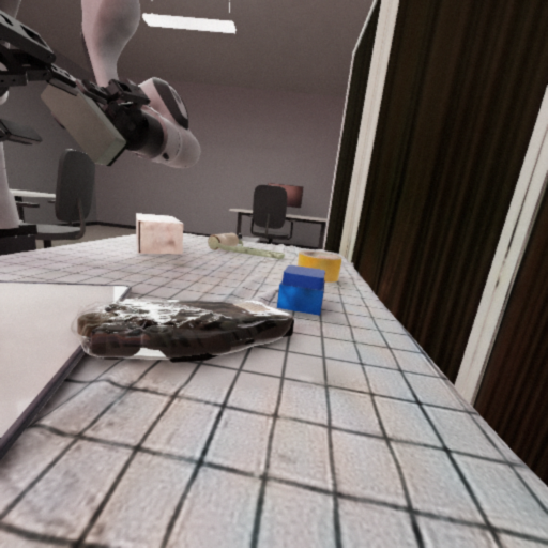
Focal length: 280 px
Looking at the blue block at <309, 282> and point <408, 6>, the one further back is point <408, 6>.
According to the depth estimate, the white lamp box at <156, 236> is 65.2 cm from the camera.
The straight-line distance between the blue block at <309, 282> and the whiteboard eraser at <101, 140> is 33.5 cm.
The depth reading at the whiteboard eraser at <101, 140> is 36.6 cm.
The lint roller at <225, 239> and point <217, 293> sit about 38.4 cm from each other.
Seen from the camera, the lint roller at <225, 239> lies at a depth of 79.6 cm.
